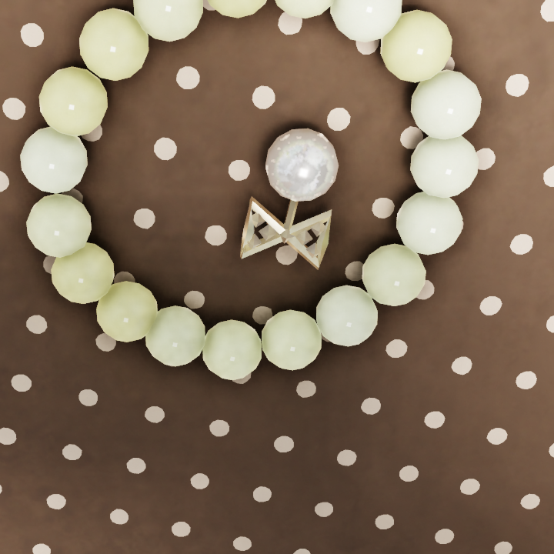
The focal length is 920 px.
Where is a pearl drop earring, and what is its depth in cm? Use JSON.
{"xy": [293, 163], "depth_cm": 13.6}
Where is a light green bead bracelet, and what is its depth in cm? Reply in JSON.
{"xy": [383, 276], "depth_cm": 14.6}
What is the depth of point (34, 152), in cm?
13.8
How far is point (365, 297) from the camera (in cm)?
15.0
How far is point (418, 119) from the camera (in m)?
0.14
